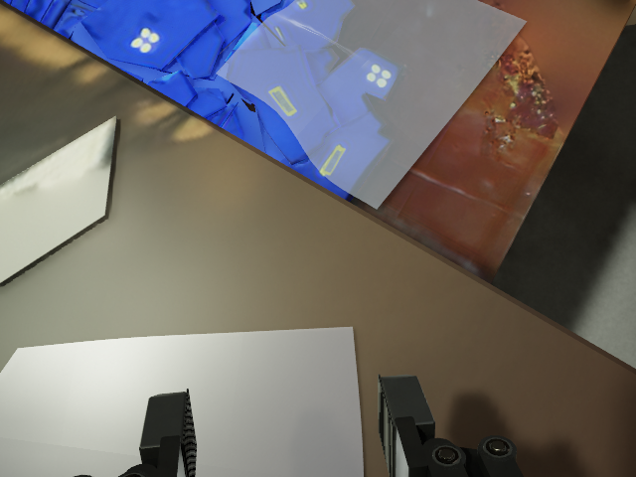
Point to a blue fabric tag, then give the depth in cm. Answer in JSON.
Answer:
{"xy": [197, 52], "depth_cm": 45.3}

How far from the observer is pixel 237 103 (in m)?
0.445

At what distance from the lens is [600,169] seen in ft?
3.068

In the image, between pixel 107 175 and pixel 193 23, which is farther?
pixel 193 23

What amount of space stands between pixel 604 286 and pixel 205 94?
24.95 inches

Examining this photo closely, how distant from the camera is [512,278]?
0.915 metres

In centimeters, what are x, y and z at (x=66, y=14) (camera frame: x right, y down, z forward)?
(-15.3, -13.6, 46.4)

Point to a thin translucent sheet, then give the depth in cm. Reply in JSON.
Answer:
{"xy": [381, 57], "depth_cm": 44.9}

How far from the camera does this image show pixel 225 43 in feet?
1.492

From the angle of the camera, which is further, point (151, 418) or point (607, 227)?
point (607, 227)

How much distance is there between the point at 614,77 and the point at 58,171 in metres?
0.859

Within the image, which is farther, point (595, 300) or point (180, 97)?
point (595, 300)

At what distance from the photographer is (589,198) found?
0.929 m

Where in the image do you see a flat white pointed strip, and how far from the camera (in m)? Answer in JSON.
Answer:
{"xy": [81, 179], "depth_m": 0.251}

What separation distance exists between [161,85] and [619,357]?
0.671m

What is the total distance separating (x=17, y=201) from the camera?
9.87 inches

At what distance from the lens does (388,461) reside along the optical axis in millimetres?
167

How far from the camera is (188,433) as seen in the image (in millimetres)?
161

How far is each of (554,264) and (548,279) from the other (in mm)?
20

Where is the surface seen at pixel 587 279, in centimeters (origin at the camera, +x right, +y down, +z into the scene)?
(32.3, 4.9, 91.2)
